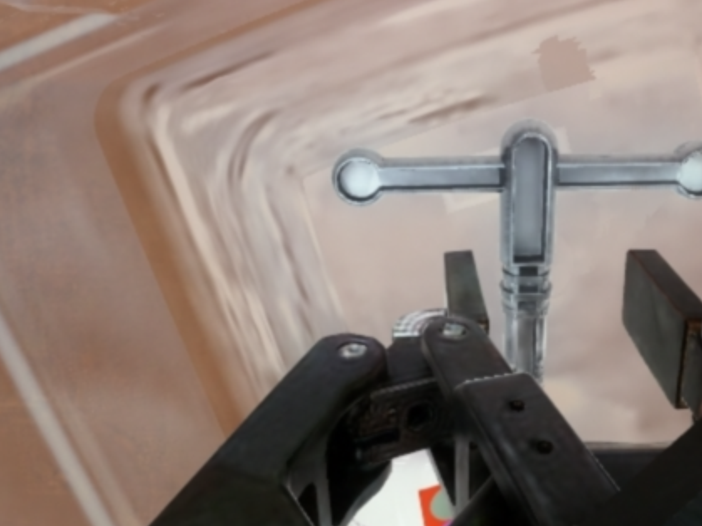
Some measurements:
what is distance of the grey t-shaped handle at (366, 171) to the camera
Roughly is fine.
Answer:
20 cm
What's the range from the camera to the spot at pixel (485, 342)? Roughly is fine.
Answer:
12 cm
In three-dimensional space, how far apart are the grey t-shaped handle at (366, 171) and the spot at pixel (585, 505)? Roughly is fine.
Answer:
13 cm
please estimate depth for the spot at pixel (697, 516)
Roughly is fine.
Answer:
8 cm
